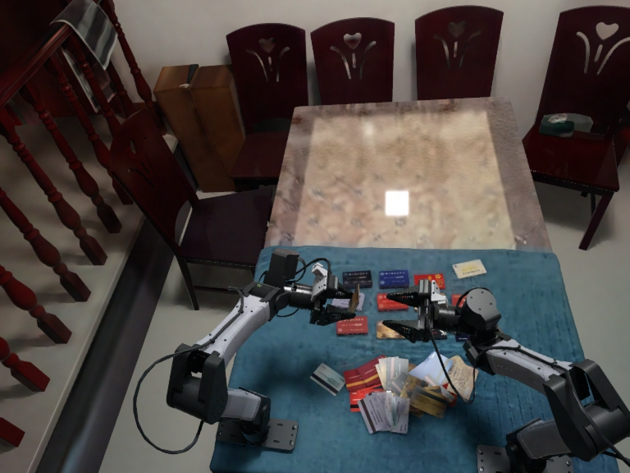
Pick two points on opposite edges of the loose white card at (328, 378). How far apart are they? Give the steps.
Actual size ≈ 8.4 cm
Endpoints: (315, 369), (341, 388)
Apparent size = sqrt((341 - 315)^2 + (388 - 369)^2) = 32 px
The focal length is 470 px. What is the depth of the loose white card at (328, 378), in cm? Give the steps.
Depth = focal length * actual size / apparent size = 470 * 8.4 / 32 = 123.4 cm
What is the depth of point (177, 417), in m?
2.02
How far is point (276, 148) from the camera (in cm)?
250.3
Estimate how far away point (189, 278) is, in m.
2.19
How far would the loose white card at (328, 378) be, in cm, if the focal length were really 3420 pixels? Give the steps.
Depth = focal length * actual size / apparent size = 3420 * 8.4 / 32 = 897.8 cm
